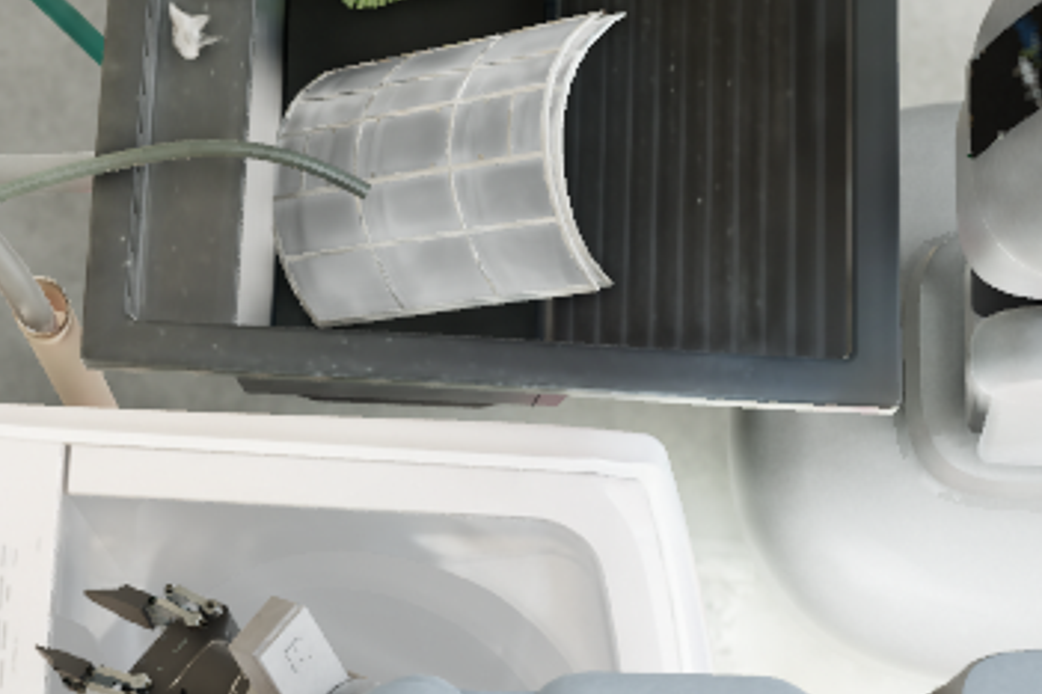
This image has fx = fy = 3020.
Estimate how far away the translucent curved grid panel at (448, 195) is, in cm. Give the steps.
True size ≈ 22.0 cm
Edge pixels: (429, 51), (463, 308)
Apparent size = √((463 − 429)² + (308 − 51)²) = 259 px
Depth = focal length × true size / apparent size = 3020 × 22.0 / 259 = 256.5 cm
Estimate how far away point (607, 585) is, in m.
2.08
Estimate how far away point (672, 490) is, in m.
2.15
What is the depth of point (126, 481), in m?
2.07
